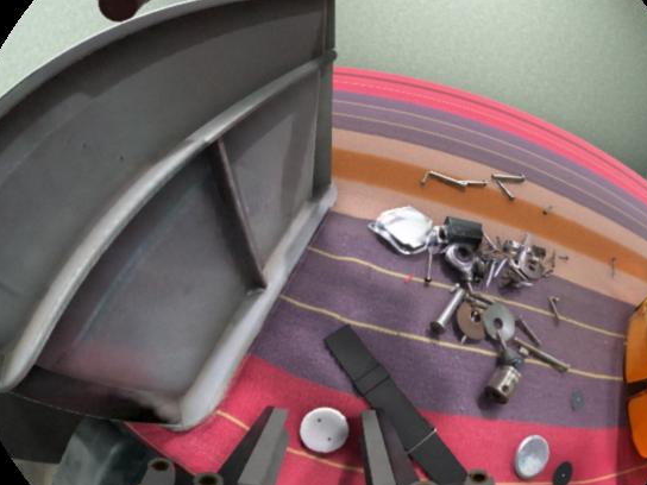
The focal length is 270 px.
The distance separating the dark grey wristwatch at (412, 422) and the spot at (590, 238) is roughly 28.6 cm.
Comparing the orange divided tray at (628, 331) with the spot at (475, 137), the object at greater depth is the spot at (475, 137).
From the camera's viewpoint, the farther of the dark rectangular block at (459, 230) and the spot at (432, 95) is the spot at (432, 95).
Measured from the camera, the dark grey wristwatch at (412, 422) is 12.3 cm away.
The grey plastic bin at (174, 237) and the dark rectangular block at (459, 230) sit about 18.0 cm from each other.
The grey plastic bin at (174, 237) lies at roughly 9.0 cm from the camera.
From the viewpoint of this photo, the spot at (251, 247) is 13.7 cm away.
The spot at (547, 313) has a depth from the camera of 15.6 cm.
